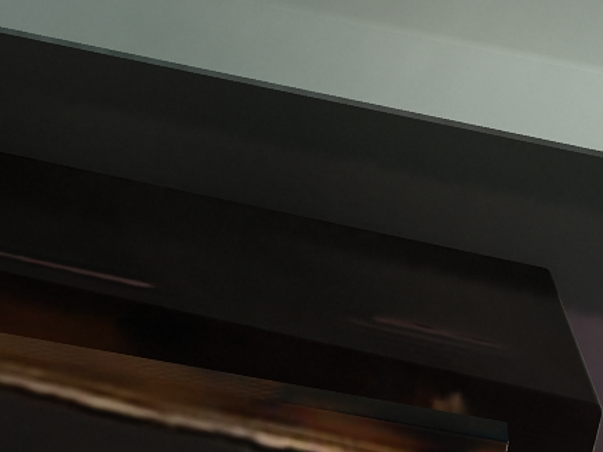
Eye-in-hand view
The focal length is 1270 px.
I need the actual distance from point (47,324) to point (108,260), not the on-screen one. Measure in cm.
=> 7.6 cm
Tell me how far into the scene point (47,324) sits, measured from the camera. Measure in cm.
=> 63.6 cm
camera to point (581,429) distance pls
Measure in cm.
=> 61.2 cm
So how far away from us is point (235,44) in this picture? Measure in cm.
=> 29.1 cm
Kindly provide the distance between point (581,429) and point (235,44). Measure in cm.
=> 38.1 cm
